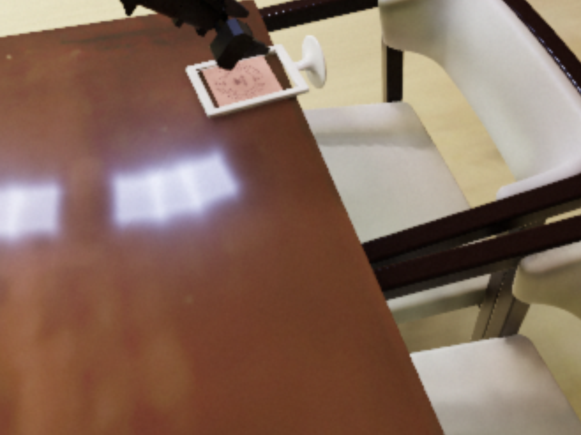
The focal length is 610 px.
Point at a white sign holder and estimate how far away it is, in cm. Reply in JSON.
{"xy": [249, 80], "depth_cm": 98.1}
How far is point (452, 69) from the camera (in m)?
1.275
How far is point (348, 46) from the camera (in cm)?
223.2
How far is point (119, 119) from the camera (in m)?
0.935
